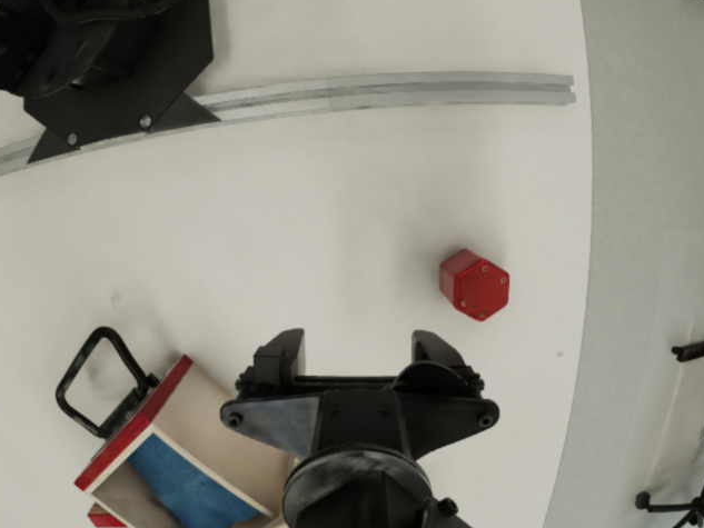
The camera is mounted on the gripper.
### At what distance from the camera does the red hexagonal block at (477,276) appear? I need it in millimeters. Just the number.
252

### How much distance separates the camera from the drawer at (220,452)? I need it in millimeters. Just the number.
244

### Do you think the spot at pixel (374,337) or the spot at pixel (329,392) is closer to the camera?
spot at pixel (329,392)

### What is the Euclidean distance between the red hexagonal block at (477,276) and the drawer at (220,452)? I need it in millimeters. Just the number.
206

